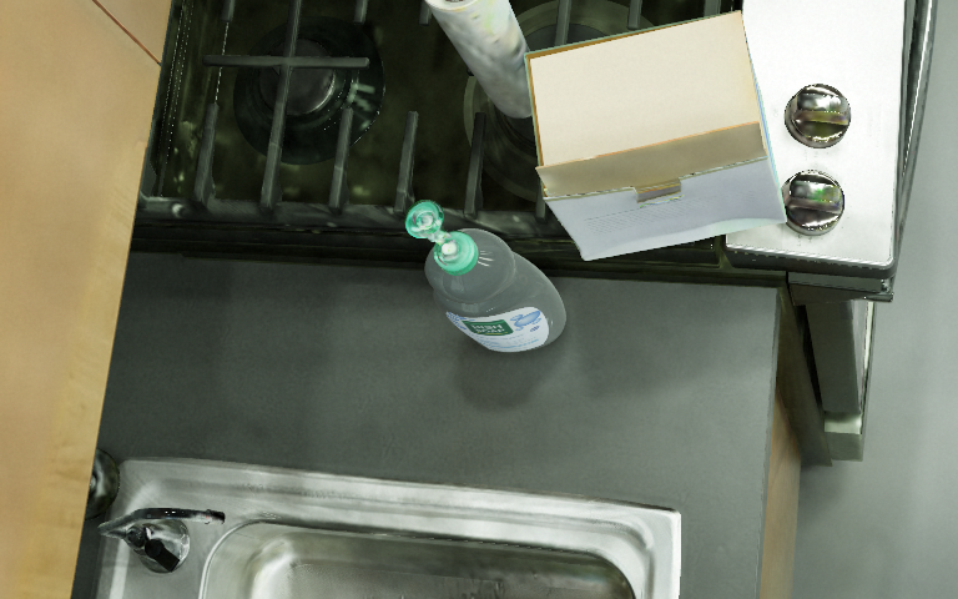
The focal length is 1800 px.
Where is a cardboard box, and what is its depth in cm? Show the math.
Pixel: (611, 102)
Edge pixels: (537, 161), (765, 115)
Apparent size = √((765 − 537)² + (161 − 115)²) = 233 px
Real size ≈ 15.8 cm
Distance = focal length × real size / apparent size = 1800 × 15.8 / 233 = 122.1 cm
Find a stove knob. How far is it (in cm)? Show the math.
Pixel: (818, 216)
Edge pixels: (809, 169), (819, 235)
Apparent size = √((819 − 809)² + (235 − 169)²) = 67 px
Real size ≈ 5.1 cm
Distance = focal length × real size / apparent size = 1800 × 5.1 / 67 = 137.0 cm
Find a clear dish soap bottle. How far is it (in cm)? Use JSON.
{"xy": [515, 302], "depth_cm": 136.1}
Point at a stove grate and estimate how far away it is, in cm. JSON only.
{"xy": [193, 210], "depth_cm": 149.2}
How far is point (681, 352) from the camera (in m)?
1.460
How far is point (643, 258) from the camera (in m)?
1.442
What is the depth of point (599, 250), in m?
1.371
